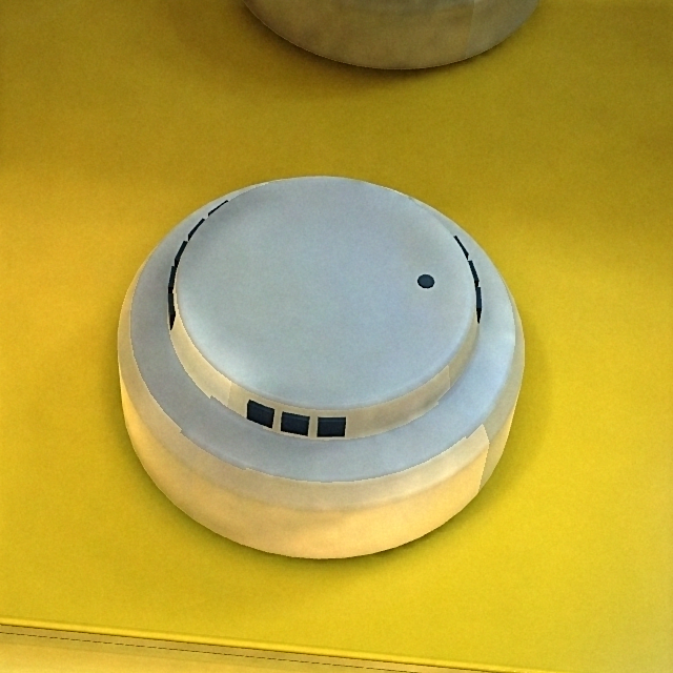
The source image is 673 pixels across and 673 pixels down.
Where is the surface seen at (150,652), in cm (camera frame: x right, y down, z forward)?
(-4.2, 7.1, 45.5)

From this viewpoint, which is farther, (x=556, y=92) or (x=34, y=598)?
(x=556, y=92)

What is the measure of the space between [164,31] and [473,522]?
0.594 feet

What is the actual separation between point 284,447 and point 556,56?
18.1 cm

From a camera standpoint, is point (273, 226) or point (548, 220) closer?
point (273, 226)

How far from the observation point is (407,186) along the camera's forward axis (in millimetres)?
544

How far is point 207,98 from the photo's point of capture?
1.835 feet

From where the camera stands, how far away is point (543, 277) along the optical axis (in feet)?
1.73

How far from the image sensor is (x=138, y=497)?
479 millimetres

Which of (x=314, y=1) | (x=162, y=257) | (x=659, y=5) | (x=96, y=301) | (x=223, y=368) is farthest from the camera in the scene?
(x=659, y=5)

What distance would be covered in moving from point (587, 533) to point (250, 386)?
9.3 centimetres

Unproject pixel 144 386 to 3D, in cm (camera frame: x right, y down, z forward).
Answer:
(-4.4, 1.1, 46.1)

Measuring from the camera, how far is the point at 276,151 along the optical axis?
1.800 feet

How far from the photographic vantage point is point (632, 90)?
22.46 inches

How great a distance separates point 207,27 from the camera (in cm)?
57.6

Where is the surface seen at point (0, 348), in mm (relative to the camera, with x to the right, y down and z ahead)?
(-84, 3, 503)

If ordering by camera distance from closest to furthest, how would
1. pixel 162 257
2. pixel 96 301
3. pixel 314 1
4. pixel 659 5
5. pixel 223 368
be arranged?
1. pixel 223 368
2. pixel 162 257
3. pixel 96 301
4. pixel 314 1
5. pixel 659 5

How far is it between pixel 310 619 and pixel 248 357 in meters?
0.06

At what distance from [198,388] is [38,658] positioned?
7.0cm

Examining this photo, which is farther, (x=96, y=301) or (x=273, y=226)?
(x=96, y=301)

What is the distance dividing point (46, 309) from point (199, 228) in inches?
2.33

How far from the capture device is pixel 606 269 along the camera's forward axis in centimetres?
53.0

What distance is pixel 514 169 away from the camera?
55.0 cm
